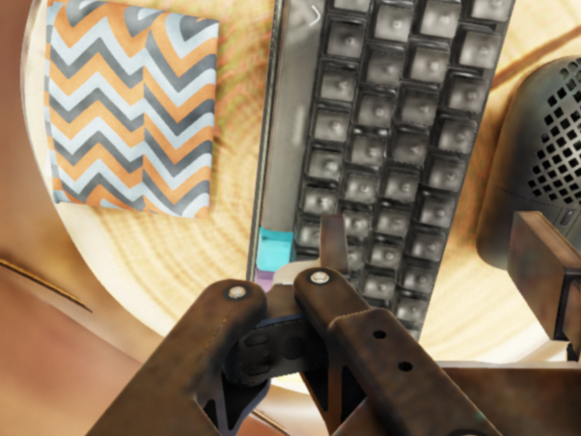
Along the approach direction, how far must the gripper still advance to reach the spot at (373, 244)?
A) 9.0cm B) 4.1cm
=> A)
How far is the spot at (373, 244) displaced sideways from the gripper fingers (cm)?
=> Left 0.6cm.
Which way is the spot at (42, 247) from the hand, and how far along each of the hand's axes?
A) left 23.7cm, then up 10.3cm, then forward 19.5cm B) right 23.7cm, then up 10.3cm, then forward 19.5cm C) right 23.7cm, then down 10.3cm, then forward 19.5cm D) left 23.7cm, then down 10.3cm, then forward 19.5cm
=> D)
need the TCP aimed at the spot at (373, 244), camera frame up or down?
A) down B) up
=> A)
